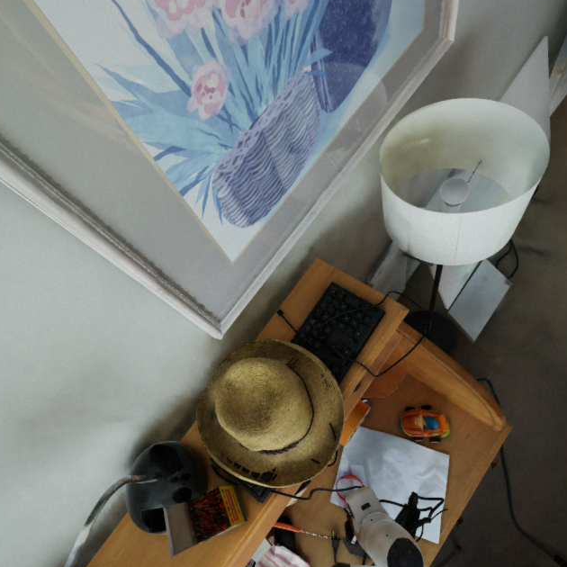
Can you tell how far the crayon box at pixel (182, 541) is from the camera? 0.647 m
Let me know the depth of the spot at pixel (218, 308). 0.761 m
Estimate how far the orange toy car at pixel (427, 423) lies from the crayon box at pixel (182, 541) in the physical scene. 0.721 m
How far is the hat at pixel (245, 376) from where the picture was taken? 0.751 m
